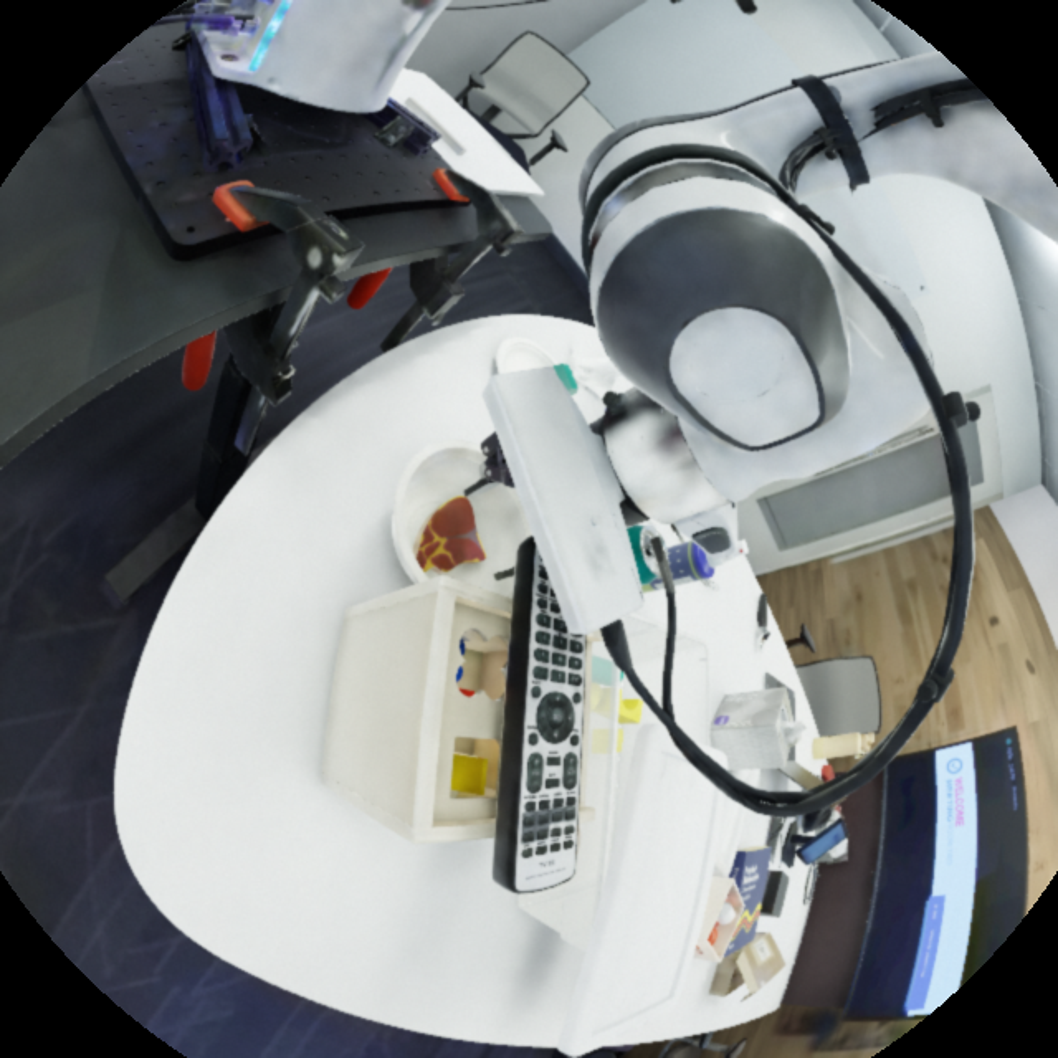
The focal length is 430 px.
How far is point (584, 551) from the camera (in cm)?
20.2
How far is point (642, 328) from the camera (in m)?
0.124
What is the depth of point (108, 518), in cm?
64.5
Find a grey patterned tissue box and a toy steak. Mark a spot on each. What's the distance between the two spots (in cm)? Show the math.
Grey patterned tissue box: at (762, 736), depth ~ 60.5 cm
Toy steak: at (445, 524), depth ~ 38.1 cm
Offset in the image plane ~ 59.1 cm
Depth offset = 60.5 - 38.1 = 22.4 cm
Distance = sqrt(offset in the image plane**2 + depth offset**2) = sqrt(59.1**2 + 22.4**2) = 63.2 cm
